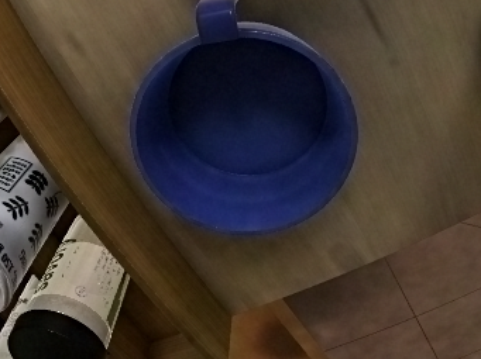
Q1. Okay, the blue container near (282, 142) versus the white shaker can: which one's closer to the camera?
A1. the white shaker can

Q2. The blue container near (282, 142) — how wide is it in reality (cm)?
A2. 10.8 cm

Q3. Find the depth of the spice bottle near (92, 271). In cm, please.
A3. 23.9 cm

